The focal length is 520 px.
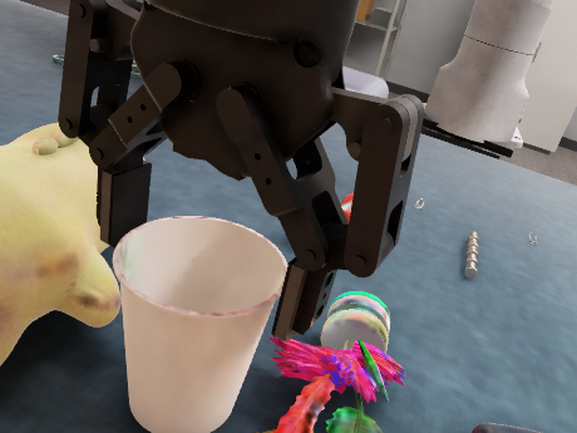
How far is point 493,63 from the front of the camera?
2.459ft

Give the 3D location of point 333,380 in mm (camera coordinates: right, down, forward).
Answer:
(23, 83, 260)

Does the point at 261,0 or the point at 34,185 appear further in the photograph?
the point at 34,185

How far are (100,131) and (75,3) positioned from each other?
0.050 metres

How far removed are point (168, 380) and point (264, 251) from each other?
0.235 feet

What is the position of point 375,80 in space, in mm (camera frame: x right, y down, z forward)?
(177, -275, 1036)

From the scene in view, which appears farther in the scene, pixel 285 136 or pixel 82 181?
pixel 82 181

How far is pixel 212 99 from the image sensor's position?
0.182 metres

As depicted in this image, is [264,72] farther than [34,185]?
No

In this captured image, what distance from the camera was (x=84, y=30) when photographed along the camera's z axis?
0.200 metres

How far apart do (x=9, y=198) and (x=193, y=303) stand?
100 mm

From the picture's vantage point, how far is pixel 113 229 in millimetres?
233

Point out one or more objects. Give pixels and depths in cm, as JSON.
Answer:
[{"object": "white paper cup", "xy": [178, 280], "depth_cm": 26.7}]

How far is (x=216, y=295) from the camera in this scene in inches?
10.74

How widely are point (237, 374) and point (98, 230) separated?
0.124 meters

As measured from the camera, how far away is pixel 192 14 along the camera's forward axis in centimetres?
14.6

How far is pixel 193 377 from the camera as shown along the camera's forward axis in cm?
21.9

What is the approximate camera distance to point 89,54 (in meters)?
0.203
